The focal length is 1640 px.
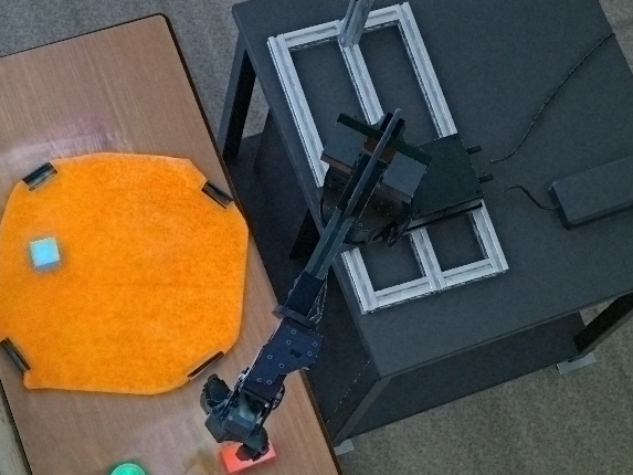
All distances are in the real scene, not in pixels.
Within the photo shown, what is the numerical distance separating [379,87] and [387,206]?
258mm

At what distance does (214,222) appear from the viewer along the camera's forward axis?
1.985m

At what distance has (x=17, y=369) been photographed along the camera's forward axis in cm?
190.0

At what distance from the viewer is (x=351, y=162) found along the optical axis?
1654 mm

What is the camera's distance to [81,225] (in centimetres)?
196.2

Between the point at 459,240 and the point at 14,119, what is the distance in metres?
0.574

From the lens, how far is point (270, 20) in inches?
84.09

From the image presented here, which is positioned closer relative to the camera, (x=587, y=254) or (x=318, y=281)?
(x=318, y=281)

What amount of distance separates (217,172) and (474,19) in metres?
0.427

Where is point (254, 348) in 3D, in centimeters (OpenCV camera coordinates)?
(-7.4, 13.2, 194.5)

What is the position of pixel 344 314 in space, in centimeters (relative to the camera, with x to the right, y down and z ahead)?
(4.3, 12.0, 254.7)

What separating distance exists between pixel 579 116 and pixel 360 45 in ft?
0.989

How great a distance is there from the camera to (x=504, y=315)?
205.2 centimetres

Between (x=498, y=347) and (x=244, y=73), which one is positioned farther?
(x=498, y=347)

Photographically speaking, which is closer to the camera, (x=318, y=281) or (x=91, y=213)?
(x=318, y=281)

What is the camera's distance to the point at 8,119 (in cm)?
199.3

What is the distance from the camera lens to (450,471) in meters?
2.644
